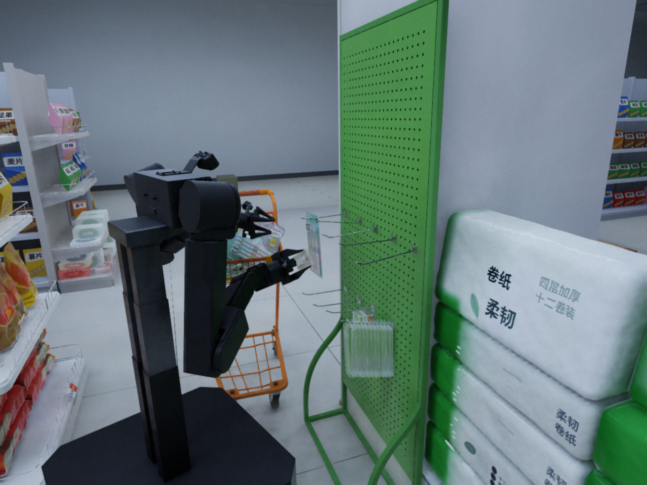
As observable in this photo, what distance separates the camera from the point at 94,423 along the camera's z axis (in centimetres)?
188.6

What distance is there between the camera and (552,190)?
1.300m

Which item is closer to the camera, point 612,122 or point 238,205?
point 238,205

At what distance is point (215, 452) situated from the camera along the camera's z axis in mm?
1374

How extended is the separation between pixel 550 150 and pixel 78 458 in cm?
170.0

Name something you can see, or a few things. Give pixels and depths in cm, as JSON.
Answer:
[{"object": "red snack packet", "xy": [35, 391], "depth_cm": 190.6}, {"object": "clear plastic pack", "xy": [349, 343], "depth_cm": 130.6}, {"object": "green pegboard stand", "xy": [363, 37], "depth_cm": 133.4}]

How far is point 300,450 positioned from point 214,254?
3.506ft

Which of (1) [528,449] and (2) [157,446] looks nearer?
(1) [528,449]

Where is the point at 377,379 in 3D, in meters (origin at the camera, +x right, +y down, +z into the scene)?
(0.187, 0.475, 1.520)

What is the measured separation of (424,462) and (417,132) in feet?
3.334

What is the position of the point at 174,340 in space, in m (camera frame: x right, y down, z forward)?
(-0.880, 0.576, 2.577)

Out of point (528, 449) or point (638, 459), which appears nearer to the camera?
point (638, 459)

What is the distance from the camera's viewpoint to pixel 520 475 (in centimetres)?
97.2

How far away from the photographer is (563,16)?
1156mm

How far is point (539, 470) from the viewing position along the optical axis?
90.1cm

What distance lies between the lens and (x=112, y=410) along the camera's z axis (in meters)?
1.968

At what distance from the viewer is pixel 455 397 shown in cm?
116.9

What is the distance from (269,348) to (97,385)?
871 millimetres
